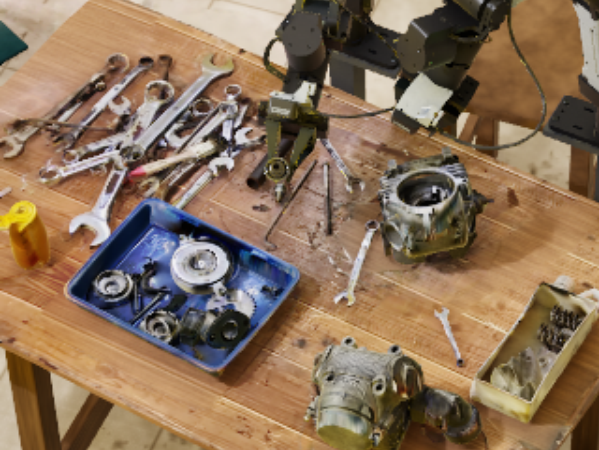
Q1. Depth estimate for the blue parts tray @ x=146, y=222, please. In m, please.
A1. The camera is 4.26m from the blue parts tray @ x=146, y=222.

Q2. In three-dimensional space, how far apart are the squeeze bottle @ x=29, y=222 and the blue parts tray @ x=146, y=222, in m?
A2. Straight line: 0.19m.

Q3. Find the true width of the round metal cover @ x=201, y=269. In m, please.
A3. About 0.09m.

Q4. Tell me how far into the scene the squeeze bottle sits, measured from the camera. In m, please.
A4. It's roughly 4.14m from the lens.

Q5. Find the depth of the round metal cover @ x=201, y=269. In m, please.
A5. That's 4.18m.

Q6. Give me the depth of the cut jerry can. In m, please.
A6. Looks like 4.14m.

